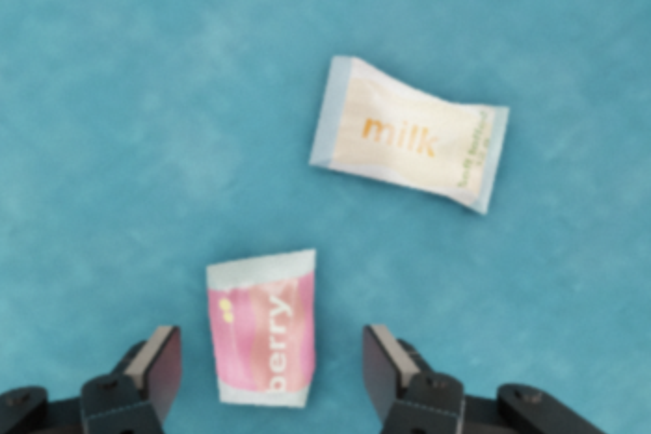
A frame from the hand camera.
Give me the width of the pink wrapped candy at (259,336), please. Answer in metres. Roughly is fine. Answer in JSON.
Answer:
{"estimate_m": 0.04}
The pink wrapped candy at (259,336) is how far from the camera? Answer in metres. Roughly is fine. Answer in JSON.
Answer:
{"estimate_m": 0.15}
Whats the length of the pink wrapped candy at (259,336)
Answer in metres. Roughly is fine. Answer in JSON.
Answer:
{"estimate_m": 0.06}
